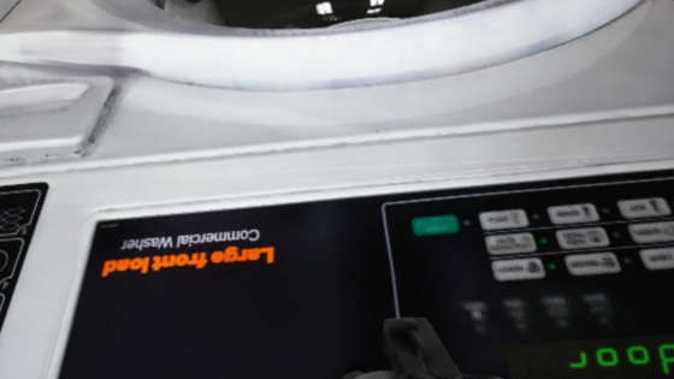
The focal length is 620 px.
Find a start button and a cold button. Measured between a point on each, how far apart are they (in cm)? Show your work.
Start button: at (448, 220), depth ~ 32.2 cm
Cold button: at (485, 220), depth ~ 31.8 cm
Difference in the image plane ~ 1.8 cm
Depth difference = 32.2 - 31.8 = 0.4 cm
Total distance = sqrt(difference in the image plane**2 + depth difference**2) = sqrt(1.8**2 + 0.4**2) = 1.8 cm
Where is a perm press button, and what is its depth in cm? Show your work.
Pixel: (567, 241)
Edge pixels: (557, 240), (607, 236)
Span in the image = sqrt((607 - 557)**2 + (240 - 236)**2) = 50 px
Actual span ~ 2.4 cm
Depth = focal length * actual span / span in the image = 620 * 2.4 / 50 = 29.8 cm
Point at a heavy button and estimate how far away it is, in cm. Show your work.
Pixel: (532, 270)
Edge pixels: (493, 271), (542, 267)
Span in the image = sqrt((542 - 493)**2 + (271 - 267)**2) = 49 px
Actual span ~ 2.3 cm
Depth = focal length * actual span / span in the image = 620 * 2.3 / 49 = 29.1 cm
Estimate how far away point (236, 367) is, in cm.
28.6
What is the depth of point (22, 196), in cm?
37.8
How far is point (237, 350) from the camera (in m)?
0.291
